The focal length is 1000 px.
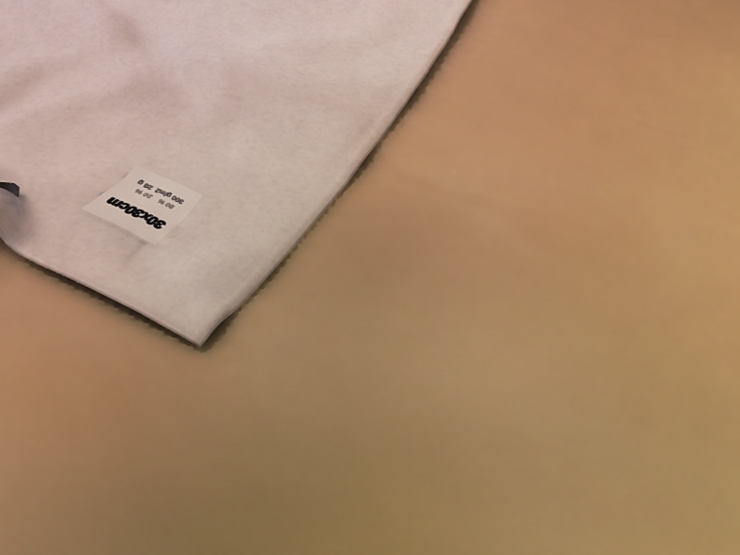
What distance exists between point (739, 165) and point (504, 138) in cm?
11.3

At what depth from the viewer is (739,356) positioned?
41.0cm

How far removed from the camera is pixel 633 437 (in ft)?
1.258

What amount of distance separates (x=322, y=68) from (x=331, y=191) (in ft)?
0.263

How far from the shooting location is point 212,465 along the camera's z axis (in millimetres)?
368

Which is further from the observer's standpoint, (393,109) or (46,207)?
(393,109)

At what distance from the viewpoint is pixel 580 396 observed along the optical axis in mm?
394

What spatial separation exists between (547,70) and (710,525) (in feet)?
0.839

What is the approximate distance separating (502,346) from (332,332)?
0.227 feet

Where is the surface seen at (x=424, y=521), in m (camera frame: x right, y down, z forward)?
(0.020, 0.087, 0.357)

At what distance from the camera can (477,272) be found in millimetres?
432

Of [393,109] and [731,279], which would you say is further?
[393,109]

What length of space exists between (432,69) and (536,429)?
0.216 m

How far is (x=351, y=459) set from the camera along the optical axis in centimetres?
37.2

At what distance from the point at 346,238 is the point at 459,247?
5.0 centimetres

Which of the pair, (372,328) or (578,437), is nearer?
(578,437)

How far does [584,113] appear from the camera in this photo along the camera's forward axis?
502 mm

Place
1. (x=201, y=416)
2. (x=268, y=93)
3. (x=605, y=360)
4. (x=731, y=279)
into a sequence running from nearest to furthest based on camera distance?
1. (x=201, y=416)
2. (x=605, y=360)
3. (x=731, y=279)
4. (x=268, y=93)

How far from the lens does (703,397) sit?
396mm

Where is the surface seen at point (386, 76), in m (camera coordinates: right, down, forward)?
(0.008, -0.101, 0.503)

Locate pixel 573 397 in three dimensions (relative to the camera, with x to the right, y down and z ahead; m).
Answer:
(0.080, 0.047, 0.394)

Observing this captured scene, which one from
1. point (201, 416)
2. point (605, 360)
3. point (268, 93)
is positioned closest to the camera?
point (201, 416)

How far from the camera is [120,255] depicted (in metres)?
0.426
